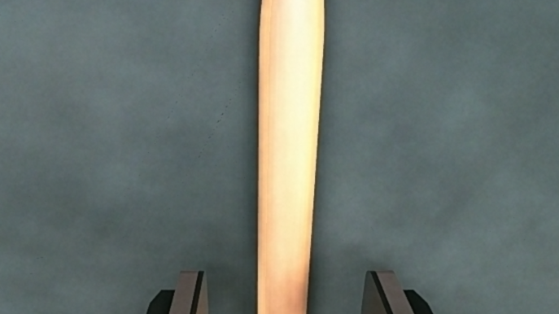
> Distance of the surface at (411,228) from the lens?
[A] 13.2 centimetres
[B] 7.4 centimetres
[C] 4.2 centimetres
A
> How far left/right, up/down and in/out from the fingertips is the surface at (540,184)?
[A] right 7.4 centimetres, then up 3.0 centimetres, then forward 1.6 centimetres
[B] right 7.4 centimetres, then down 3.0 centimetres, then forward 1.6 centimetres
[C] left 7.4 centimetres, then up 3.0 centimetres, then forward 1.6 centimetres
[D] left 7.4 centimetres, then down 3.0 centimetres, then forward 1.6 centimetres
A
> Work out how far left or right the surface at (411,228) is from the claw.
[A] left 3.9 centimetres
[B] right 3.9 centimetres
B
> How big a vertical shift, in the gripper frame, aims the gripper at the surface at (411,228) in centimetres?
up 1.5 centimetres
